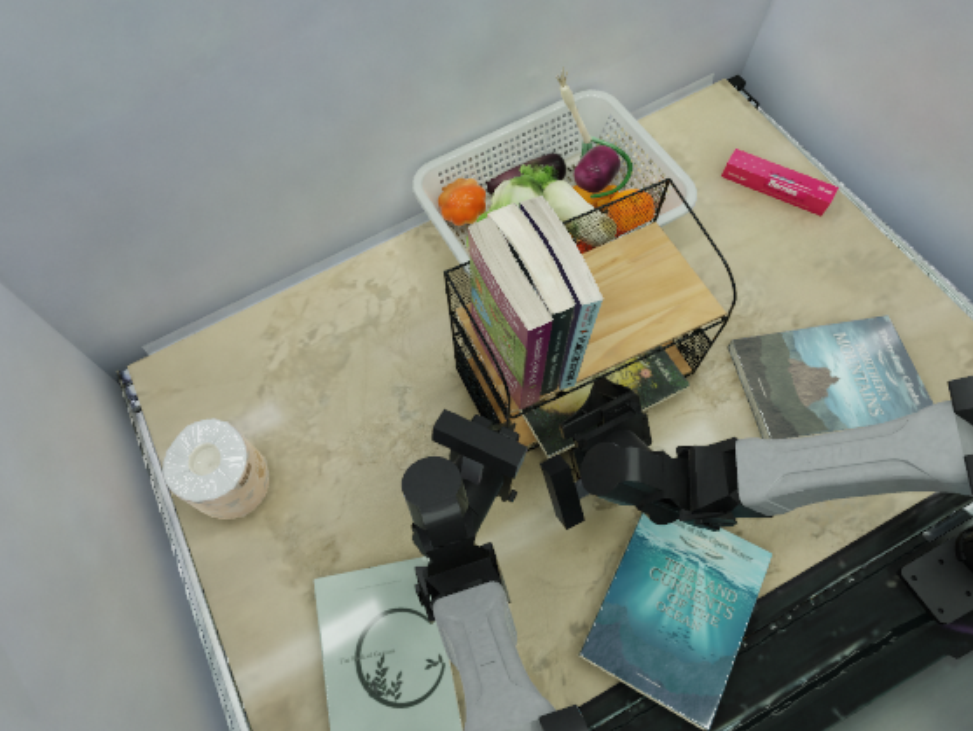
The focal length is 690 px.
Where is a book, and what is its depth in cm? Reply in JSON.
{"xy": [538, 264], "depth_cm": 64.1}
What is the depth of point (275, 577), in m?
0.894
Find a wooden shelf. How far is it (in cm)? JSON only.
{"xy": [631, 319], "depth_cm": 82.4}
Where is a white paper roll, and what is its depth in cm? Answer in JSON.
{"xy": [213, 466], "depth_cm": 87.8}
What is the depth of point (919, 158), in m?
0.992
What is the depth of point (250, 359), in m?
1.041
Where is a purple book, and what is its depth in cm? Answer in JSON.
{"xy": [507, 299], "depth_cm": 63.1}
